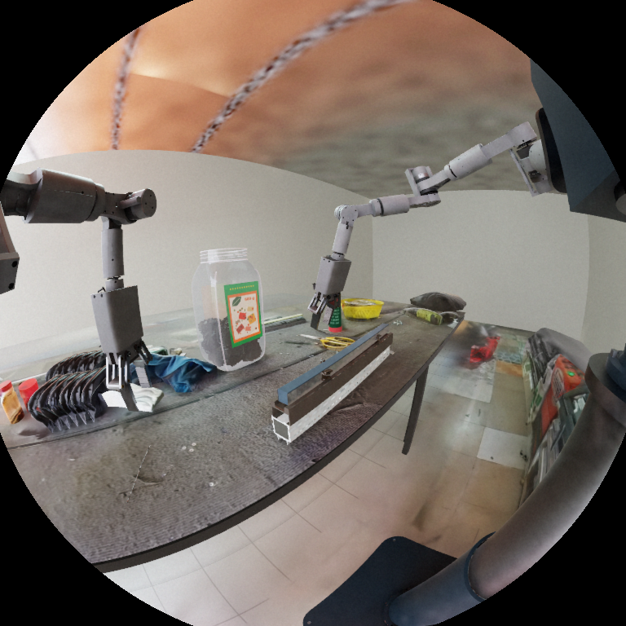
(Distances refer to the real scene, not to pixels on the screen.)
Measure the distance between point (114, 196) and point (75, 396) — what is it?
1.122 ft

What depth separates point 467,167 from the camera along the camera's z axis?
0.417 metres

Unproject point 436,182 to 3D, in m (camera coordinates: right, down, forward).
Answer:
(0.360, -0.379, 0.532)

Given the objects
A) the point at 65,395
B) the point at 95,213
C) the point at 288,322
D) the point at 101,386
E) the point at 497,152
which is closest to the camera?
the point at 95,213

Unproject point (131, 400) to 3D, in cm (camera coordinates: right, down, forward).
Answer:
(-30.4, 14.7, 28.4)

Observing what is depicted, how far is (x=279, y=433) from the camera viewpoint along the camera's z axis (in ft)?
0.951

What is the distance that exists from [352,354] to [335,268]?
0.874ft

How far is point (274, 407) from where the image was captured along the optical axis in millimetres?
288

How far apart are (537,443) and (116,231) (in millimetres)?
1911

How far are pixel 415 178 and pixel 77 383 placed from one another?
3.240 ft

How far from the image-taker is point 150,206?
0.262m

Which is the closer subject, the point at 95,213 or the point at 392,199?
the point at 95,213

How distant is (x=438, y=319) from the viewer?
821 millimetres

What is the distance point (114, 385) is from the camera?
0.251 metres

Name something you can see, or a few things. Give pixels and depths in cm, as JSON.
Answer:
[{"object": "long blue strip", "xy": [311, 378], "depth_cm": 30.4}, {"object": "clear plastic jar", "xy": [240, 318], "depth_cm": 49.7}, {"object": "white rag", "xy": [144, 401], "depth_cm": 30.6}, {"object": "blue cloth", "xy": [180, 369], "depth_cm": 43.5}, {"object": "dark brown profile bar", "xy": [319, 396], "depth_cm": 31.4}]

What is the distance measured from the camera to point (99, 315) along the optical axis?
0.787ft

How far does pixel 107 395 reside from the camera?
27.8cm

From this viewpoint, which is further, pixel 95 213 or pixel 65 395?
pixel 65 395
